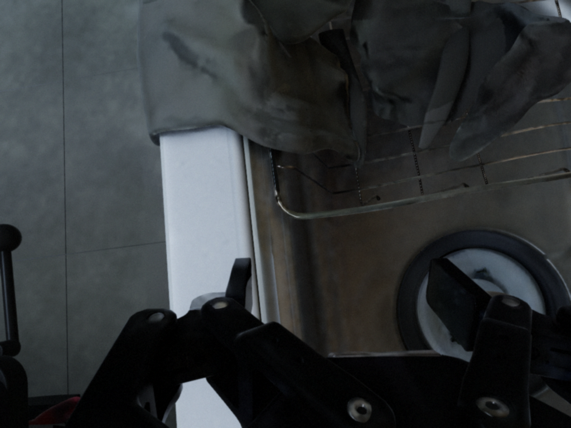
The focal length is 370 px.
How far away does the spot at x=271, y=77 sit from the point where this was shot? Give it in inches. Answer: 10.0 in
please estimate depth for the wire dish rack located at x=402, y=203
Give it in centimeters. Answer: 24.3 cm
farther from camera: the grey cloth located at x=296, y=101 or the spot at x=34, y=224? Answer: The spot at x=34, y=224
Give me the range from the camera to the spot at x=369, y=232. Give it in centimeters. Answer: 42.4 cm
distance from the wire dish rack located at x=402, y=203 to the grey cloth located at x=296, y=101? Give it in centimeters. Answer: 10.9 cm
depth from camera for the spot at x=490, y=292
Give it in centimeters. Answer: 13.5 cm
